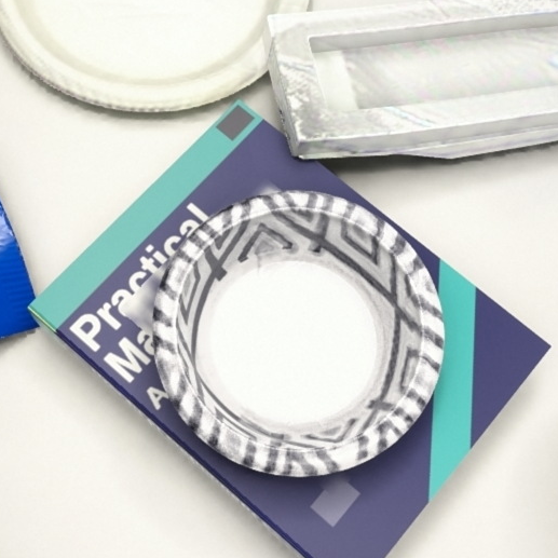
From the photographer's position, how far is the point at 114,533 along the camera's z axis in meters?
0.465

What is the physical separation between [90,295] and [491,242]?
0.260 m

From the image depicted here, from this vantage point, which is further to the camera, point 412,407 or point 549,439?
point 549,439

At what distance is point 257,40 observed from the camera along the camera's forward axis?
558mm

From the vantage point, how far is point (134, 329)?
0.456 m

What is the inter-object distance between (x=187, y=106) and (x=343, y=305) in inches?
6.89

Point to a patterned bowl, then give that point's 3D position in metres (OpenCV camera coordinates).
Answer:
[280, 314], at (0.001, 0.020, 0.461)

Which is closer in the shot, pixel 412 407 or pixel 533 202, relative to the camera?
pixel 412 407

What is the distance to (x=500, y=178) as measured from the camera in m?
0.551

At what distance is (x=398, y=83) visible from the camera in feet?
1.729

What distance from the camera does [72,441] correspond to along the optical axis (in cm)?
47.9

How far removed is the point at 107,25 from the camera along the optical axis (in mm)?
563

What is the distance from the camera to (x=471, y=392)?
0.457 metres

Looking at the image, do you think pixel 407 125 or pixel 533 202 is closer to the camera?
pixel 407 125

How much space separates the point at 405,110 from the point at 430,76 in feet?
0.166

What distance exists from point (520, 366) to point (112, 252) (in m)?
0.241

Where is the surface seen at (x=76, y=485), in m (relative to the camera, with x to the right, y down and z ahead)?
(-0.118, 0.120, 0.472)

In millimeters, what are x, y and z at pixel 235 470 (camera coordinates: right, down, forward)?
(-23, 103, 437)

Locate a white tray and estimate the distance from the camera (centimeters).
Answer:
[338,105], 51.1 centimeters
